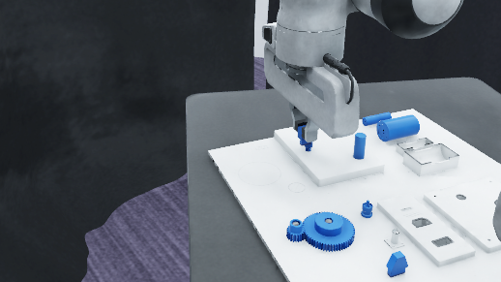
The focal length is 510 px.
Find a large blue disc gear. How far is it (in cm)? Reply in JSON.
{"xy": [344, 233], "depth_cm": 60.4}
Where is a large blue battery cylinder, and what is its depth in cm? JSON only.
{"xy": [397, 128], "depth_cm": 79.8}
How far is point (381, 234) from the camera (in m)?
0.61
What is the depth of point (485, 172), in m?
0.72
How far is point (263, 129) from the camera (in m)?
0.88
